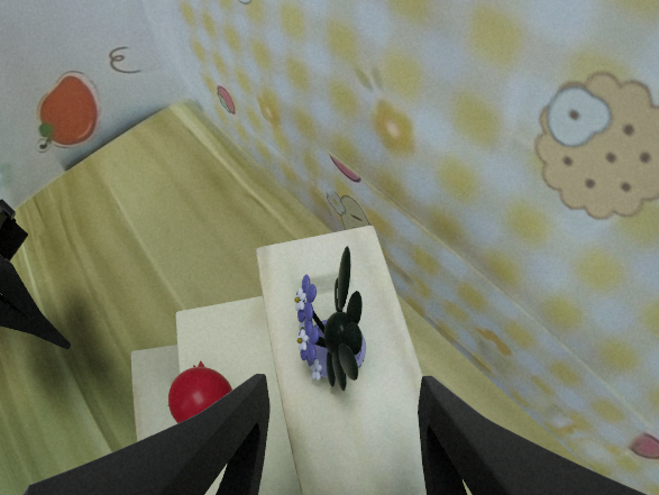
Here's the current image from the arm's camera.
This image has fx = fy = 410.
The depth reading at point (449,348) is 347 millimeters.
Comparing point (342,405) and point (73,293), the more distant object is point (73,293).
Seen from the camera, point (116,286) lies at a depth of 387 millimeters.
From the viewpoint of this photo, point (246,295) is 381 millimeters away.
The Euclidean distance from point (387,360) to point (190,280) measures 269 millimeters.
